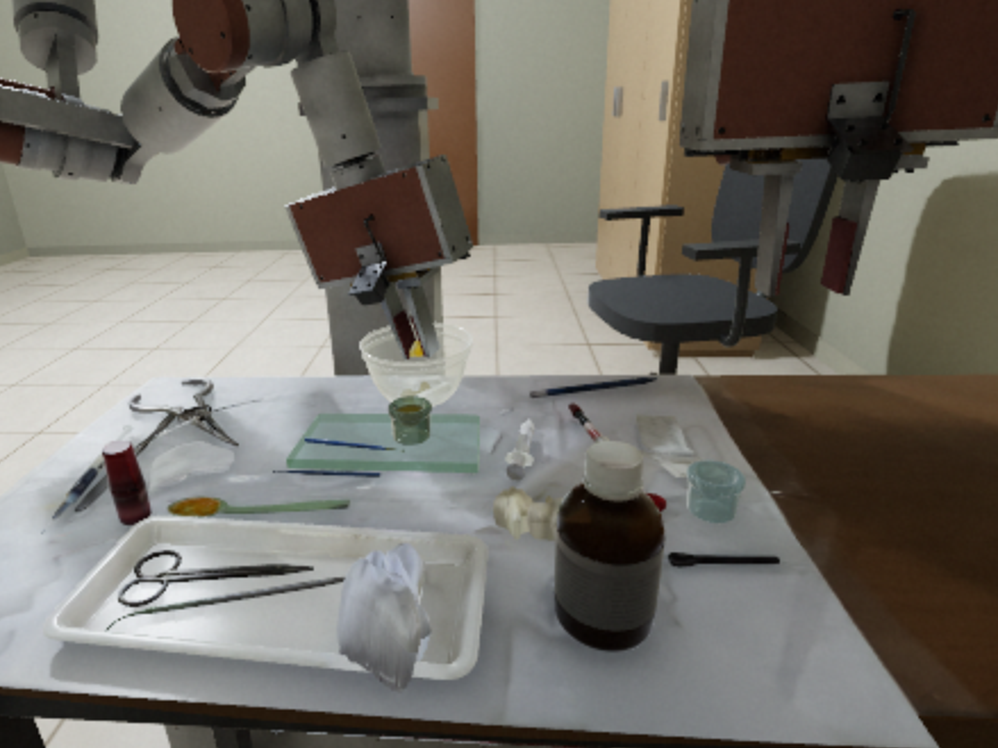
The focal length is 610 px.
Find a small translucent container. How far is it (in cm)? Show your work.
Location: (703, 492)
Edge pixels: (716, 461), (716, 522)
Size in the image = 522 - 461 = 61 px
True size ≈ 4.2 cm
Depth = focal length · true size / size in the image = 610 · 4.2 / 61 = 42.0 cm
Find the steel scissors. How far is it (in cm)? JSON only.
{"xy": [178, 576], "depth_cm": 37.9}
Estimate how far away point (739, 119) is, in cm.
32.9
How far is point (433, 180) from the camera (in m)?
0.492
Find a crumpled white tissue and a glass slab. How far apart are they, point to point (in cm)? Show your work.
Crumpled white tissue: pixel (387, 594), depth ≈ 31.4 cm
Glass slab: pixel (455, 442), depth ≈ 50.5 cm
Offset in the image plane ≈ 6.6 cm
Depth offset = 50.5 - 31.4 = 19.1 cm
Distance = √(offset in the image plane² + depth offset²) = √(6.6² + 19.1²) = 20.2 cm
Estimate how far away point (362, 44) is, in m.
0.694
